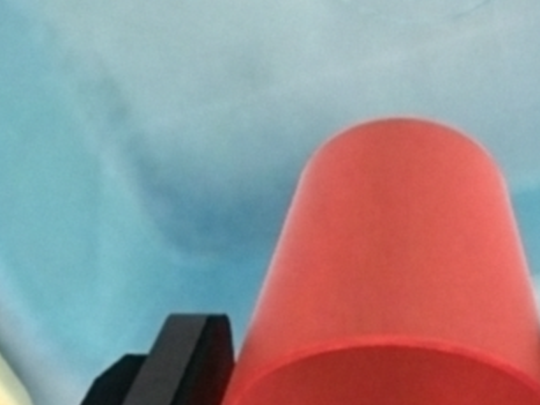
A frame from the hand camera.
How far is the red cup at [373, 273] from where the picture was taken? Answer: 9.8 centimeters.
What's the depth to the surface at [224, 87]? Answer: 22.0 centimeters.
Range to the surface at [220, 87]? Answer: 22.0 centimeters.
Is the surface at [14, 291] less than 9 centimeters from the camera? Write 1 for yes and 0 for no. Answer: 0
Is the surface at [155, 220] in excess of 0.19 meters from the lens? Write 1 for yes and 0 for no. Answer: 1
